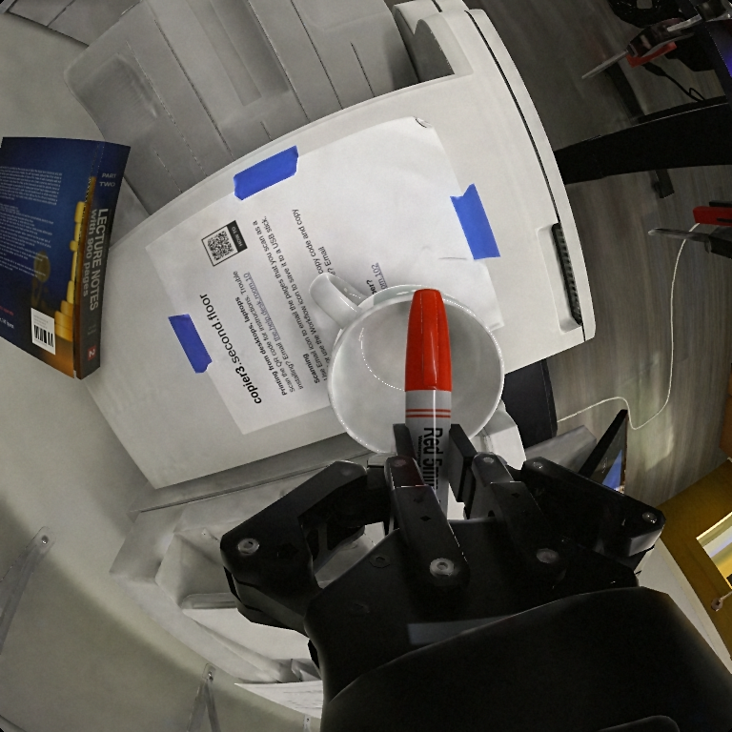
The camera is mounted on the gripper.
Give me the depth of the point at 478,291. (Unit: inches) 11.5 inches
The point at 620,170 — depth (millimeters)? 409 millimeters
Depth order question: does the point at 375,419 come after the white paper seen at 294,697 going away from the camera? no
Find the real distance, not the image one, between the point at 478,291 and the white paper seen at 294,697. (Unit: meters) 0.607 meters
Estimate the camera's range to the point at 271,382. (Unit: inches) 13.0 inches
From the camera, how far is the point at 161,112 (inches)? 10.5 inches
